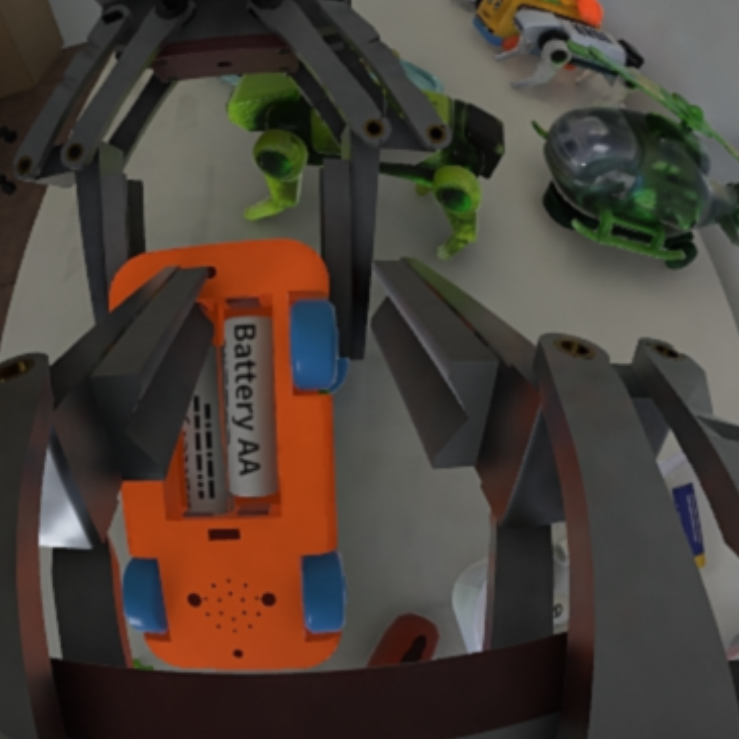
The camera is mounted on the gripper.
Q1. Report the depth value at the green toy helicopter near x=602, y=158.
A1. 0.200m

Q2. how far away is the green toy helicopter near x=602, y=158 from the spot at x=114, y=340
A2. 0.243m

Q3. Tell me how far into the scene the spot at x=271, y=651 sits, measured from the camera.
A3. 0.110m

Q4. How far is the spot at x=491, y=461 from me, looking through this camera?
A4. 0.064m

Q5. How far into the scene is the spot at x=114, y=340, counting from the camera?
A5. 0.062m

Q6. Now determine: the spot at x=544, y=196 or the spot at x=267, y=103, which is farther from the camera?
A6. the spot at x=544, y=196

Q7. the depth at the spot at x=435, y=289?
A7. 0.090m

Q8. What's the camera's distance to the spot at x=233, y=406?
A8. 0.113m

